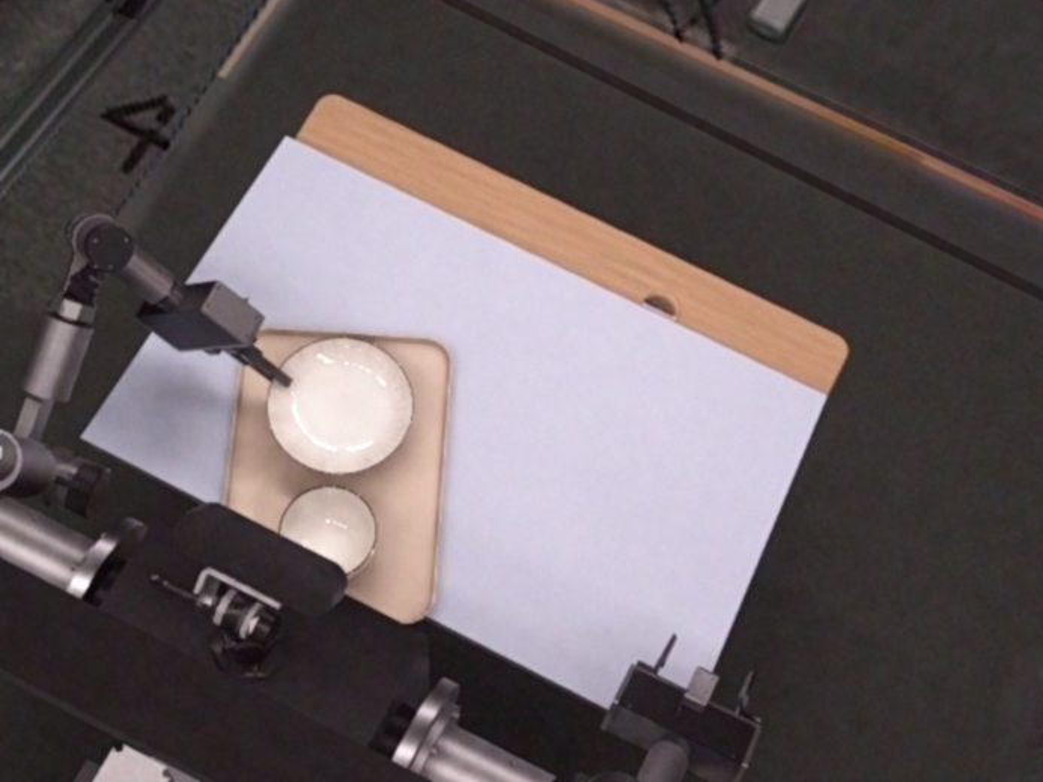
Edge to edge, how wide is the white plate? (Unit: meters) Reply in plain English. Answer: The white plate has a width of 0.18m.
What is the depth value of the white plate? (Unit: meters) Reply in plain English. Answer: The white plate is at a depth of 2.59m.
